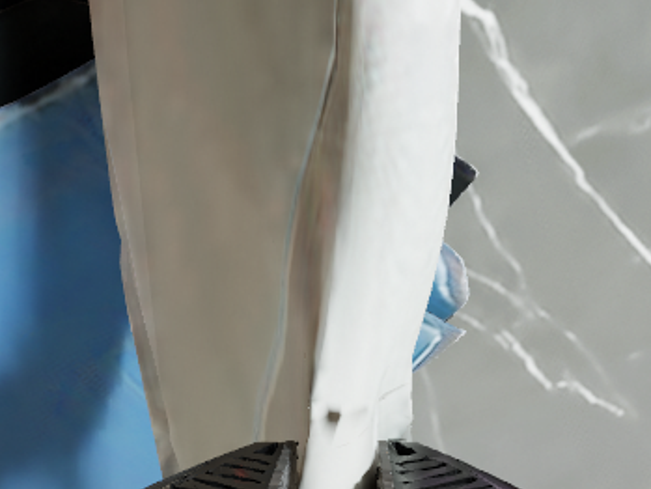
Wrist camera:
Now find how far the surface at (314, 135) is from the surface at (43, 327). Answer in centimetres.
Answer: ~34.5 cm.
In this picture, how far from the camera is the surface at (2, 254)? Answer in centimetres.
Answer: ~46.0 cm.
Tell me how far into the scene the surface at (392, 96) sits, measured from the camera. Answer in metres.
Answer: ~0.139 m.
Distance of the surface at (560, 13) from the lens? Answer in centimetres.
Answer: ~55.2 cm.
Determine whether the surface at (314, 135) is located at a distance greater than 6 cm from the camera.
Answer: Yes.
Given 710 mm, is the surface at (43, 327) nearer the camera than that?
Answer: Yes.
